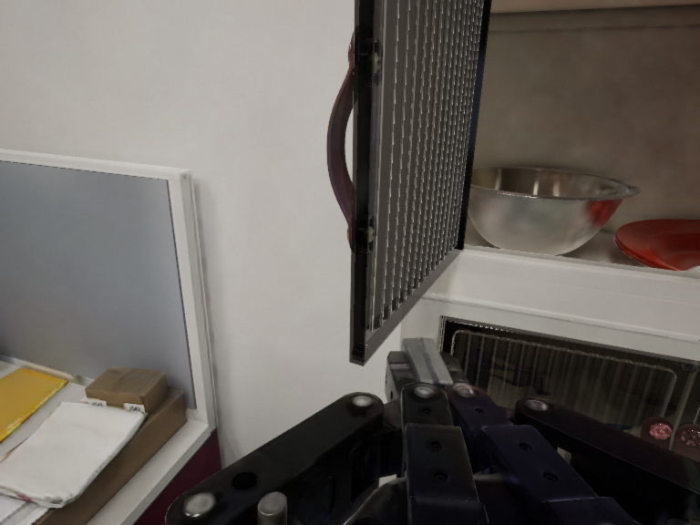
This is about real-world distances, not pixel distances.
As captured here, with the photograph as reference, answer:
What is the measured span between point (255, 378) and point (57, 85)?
0.72 m

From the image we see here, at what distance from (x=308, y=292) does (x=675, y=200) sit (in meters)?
0.58

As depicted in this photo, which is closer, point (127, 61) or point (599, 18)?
point (599, 18)

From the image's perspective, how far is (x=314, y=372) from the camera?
2.958 feet

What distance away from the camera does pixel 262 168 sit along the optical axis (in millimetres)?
787

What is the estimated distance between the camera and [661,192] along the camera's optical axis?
550 mm

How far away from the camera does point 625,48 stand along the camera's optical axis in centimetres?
51.4

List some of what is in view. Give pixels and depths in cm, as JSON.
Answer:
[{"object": "silver metal bowl", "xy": [519, 214], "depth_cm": 43.9}, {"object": "folded white bag", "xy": [69, 437], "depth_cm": 80.3}, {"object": "small carton", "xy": [110, 390], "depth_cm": 86.9}]

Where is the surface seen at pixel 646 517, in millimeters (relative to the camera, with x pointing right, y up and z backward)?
(65, -56, -96)

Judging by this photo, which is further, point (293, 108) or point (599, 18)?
point (293, 108)

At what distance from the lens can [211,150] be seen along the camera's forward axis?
0.81m

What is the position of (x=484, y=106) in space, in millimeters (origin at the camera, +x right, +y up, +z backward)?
(179, 208, -587)

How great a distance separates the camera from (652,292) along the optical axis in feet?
1.08

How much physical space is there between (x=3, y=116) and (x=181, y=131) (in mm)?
482

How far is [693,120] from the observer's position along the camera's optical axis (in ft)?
1.69

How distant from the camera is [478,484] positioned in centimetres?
9.0

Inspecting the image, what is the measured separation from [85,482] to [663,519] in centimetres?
84.9

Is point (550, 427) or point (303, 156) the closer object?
point (550, 427)
